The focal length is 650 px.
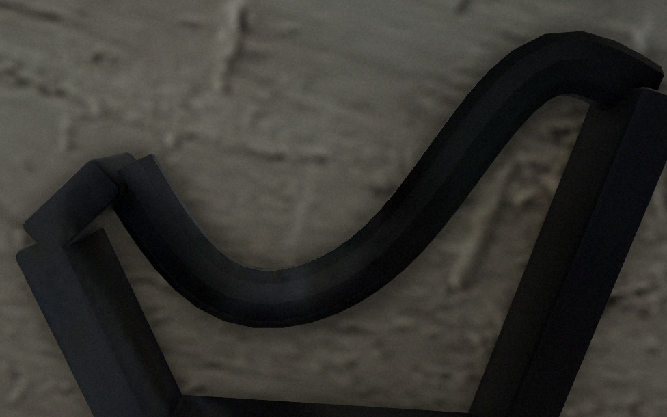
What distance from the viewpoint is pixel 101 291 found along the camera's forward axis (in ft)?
0.338

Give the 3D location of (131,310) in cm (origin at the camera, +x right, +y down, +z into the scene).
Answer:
(-3.5, 1.8, 11.1)

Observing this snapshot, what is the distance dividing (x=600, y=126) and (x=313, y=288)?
52mm

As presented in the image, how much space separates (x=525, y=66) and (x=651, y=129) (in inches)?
0.79

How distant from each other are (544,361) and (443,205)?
2.8cm

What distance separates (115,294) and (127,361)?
0.038 feet

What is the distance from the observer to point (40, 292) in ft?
0.321

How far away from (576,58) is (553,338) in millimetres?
42

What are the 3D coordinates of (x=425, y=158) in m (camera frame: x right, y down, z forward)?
(0.014, -0.008, 0.102)

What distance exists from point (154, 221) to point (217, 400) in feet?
0.118

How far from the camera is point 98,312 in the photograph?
0.326ft

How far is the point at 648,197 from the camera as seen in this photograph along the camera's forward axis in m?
0.096

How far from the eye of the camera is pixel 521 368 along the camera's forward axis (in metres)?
0.102

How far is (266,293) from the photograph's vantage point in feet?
0.337

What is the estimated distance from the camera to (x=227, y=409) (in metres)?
0.112

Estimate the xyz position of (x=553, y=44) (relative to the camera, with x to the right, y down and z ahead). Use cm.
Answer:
(3.3, -2.4, 9.7)

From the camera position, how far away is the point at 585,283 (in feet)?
0.320

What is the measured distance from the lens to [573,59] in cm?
9.6
